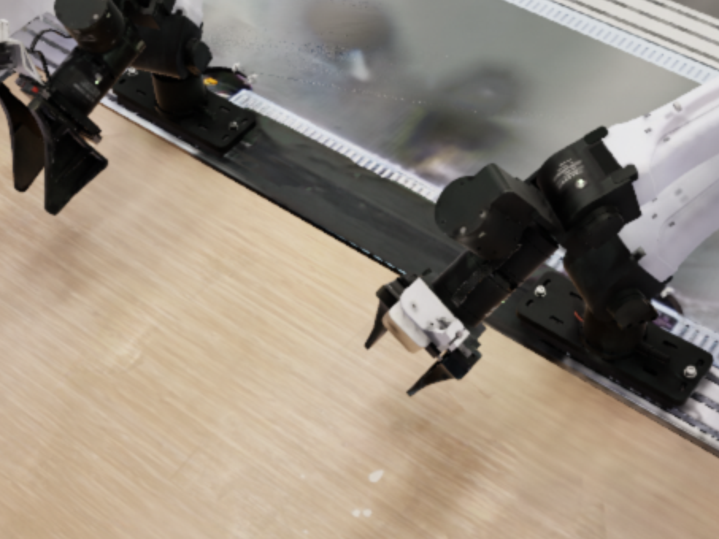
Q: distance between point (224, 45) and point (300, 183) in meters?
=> 0.29
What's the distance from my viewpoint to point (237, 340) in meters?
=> 1.32
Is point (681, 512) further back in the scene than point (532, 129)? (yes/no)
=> No.
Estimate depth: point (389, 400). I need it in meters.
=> 1.26
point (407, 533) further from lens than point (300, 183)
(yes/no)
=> No.
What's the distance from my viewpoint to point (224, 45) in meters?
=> 1.64
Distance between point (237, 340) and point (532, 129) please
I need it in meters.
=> 0.47
